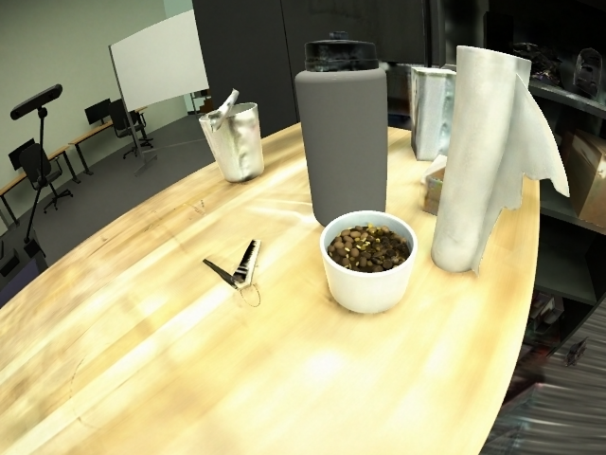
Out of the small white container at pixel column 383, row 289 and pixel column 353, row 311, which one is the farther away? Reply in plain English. Measured from the camera, the farther of the small white container at pixel column 383, row 289 and pixel column 353, row 311 is pixel column 353, row 311.
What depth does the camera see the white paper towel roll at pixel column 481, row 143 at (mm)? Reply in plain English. The camera is separated from the white paper towel roll at pixel column 481, row 143 by 161 mm.
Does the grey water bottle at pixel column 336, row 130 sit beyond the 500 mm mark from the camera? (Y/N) N
